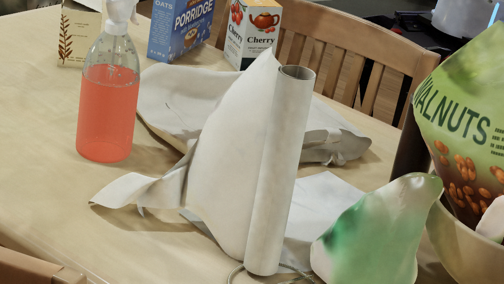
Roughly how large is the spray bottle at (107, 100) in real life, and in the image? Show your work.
Real size ≈ 19.4 cm
Opposite edges: (101, 163), (115, 35)
Size in the image = sqrt((115 - 101)^2 + (163 - 35)^2) = 129 px
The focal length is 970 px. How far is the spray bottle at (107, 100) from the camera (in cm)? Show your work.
Distance from the camera = focal length * real size / size in the image = 970 * 19.4 / 129 = 145.9 cm
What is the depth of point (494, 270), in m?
1.166
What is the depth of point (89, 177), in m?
1.394
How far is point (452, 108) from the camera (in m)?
1.263
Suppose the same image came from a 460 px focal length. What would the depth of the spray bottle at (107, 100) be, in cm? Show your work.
Distance from the camera = focal length * real size / size in the image = 460 * 19.4 / 129 = 69.2 cm
